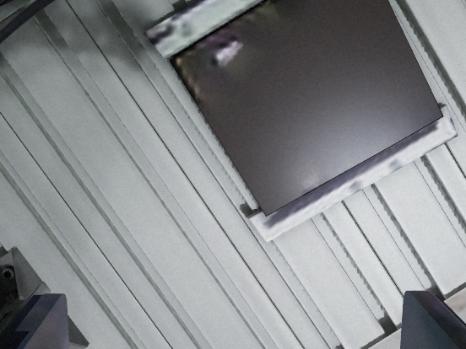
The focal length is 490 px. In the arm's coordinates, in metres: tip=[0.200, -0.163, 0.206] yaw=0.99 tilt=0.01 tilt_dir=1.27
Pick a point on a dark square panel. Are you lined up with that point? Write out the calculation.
Dark square panel: pixel (322, 95)
Going straight down, the gripper lands at: (222, 157)
Gap right in the picture ≈ 0.073 m
Gap up in the picture ≈ 0.048 m
Picture right, in the arm's axes = (cos(yaw), sin(yaw)) = (cos(0.99), sin(0.99)) = (0.549, 0.836)
Picture up, in the arm's axes = (-sin(yaw), cos(yaw)) = (-0.836, 0.549)
Move = gap right × picture right + gap up × picture up = 0.073 × (0.549, 0.836) + 0.048 × (-0.836, 0.549) = (0.000, 0.087) m
New position = tip + move = (0.200, -0.163) + (0.000, 0.087) = (0.200, -0.076) m
Distance to move = √(0.000² + 0.087²) = 0.087 m
Lined up (within 0.02 m)? 0.087 ≥ 0.02, so no
